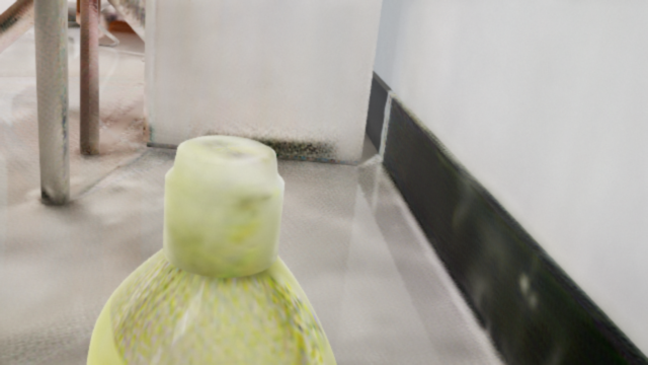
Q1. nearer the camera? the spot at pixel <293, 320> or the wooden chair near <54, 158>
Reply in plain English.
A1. In the depth comparison of the spot at pixel <293, 320> and the wooden chair near <54, 158>, the closer one is the spot at pixel <293, 320>.

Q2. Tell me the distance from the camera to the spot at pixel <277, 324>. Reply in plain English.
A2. The distance from the camera to the spot at pixel <277, 324> comes out to 177 mm.

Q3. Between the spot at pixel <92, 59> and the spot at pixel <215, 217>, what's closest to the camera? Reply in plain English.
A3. Between the spot at pixel <92, 59> and the spot at pixel <215, 217>, the one that comes first in depth is the spot at pixel <215, 217>.

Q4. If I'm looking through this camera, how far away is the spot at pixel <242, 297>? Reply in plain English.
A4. Looking through the camera, the spot at pixel <242, 297> is about 176 mm away.

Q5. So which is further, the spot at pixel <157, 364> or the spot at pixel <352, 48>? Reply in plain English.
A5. Between the spot at pixel <157, 364> and the spot at pixel <352, 48>, the object deeper in the scene is the spot at pixel <352, 48>.

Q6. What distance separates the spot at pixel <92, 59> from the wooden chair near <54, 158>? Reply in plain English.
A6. The spot at pixel <92, 59> and the wooden chair near <54, 158> sit about 240 mm from each other.

